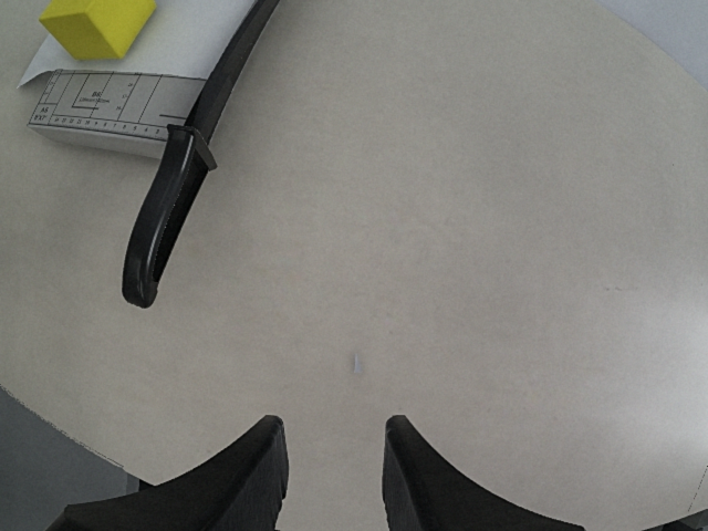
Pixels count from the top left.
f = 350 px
end effector move to the grey paper cutter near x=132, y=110 (L/R, U/D, F/B) ... 15.0cm left; 15.0cm up; 11.6cm forward
end effector line-up move for pixel x=321, y=168 ... 1.8cm left; 10.4cm up
in-hand camera vertical offset from the gripper axis to pixel x=446, y=17 ... 26.7cm up
gripper lateral delta to pixel x=645, y=149 ... 32.0cm right
L/R of pixel x=446, y=17 w.r.t. gripper ... right
